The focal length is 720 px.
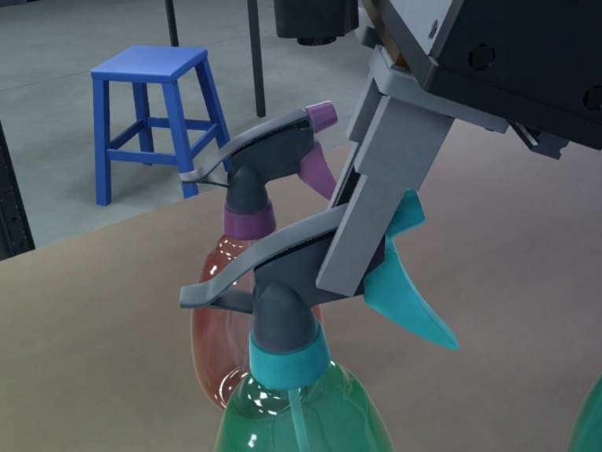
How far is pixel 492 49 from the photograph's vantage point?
0.467ft

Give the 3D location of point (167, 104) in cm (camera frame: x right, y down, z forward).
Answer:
(-40.3, -36.5, 215.5)

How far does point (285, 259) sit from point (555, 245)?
0.434 metres

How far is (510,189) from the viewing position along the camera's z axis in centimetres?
71.3

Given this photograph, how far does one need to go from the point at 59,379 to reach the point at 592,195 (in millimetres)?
509

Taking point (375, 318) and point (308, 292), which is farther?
point (375, 318)

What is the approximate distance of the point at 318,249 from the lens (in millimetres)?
247

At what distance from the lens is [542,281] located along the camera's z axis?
1.883 ft

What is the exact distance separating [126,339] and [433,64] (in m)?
0.438

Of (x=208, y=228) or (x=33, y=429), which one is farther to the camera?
(x=208, y=228)

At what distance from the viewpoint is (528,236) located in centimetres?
63.4

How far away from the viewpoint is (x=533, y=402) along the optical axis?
45.9cm

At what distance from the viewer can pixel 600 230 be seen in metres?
0.637

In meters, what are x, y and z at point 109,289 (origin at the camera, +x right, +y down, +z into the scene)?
(-0.159, 0.053, 0.594)

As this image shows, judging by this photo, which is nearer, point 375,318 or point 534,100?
point 534,100

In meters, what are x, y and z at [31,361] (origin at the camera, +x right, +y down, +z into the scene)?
(-0.195, 0.098, 0.519)

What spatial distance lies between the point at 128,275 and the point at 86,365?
116 mm

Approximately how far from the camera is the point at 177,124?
7.123ft

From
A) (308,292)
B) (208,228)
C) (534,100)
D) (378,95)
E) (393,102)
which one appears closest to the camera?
(534,100)

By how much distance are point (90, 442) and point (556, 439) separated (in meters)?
0.286

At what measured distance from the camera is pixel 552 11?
0.139 m

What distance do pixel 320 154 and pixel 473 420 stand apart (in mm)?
194

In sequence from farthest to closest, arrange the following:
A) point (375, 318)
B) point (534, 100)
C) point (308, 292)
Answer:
point (375, 318) > point (308, 292) > point (534, 100)
